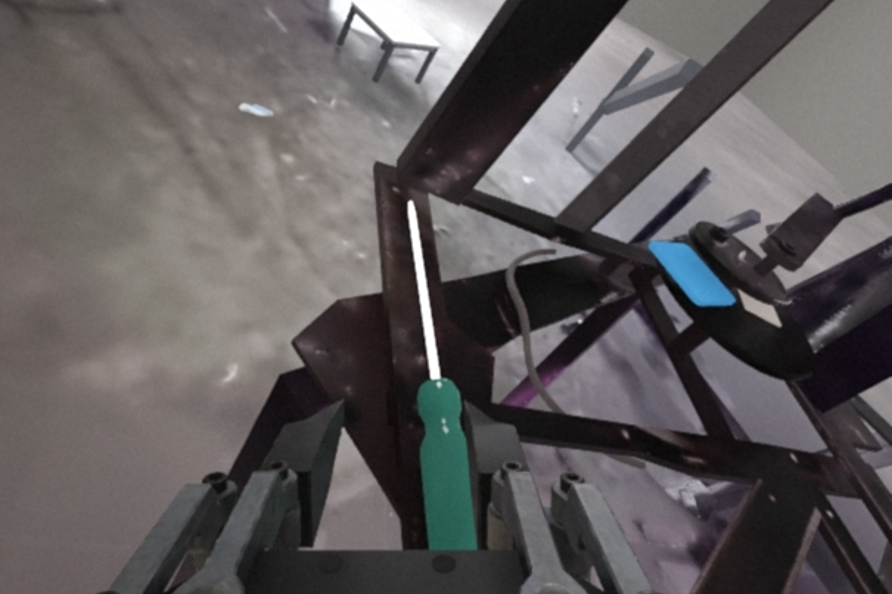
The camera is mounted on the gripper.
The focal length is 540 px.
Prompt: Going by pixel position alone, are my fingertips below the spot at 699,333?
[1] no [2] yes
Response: 2

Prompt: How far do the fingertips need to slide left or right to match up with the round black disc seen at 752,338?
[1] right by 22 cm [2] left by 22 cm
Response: 1

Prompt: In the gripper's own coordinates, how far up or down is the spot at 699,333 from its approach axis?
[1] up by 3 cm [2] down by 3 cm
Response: 2

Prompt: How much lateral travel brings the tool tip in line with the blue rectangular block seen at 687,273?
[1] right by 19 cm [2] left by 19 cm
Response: 1

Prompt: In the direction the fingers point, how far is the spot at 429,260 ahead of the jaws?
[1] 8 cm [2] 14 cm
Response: 2

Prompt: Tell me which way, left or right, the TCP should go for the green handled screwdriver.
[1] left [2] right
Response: 2

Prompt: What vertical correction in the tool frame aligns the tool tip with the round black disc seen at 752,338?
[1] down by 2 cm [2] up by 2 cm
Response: 1

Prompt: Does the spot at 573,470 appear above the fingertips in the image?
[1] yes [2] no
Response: 2

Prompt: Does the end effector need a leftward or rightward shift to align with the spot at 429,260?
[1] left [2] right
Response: 2

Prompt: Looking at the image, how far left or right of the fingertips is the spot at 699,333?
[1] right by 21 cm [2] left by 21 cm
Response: 1

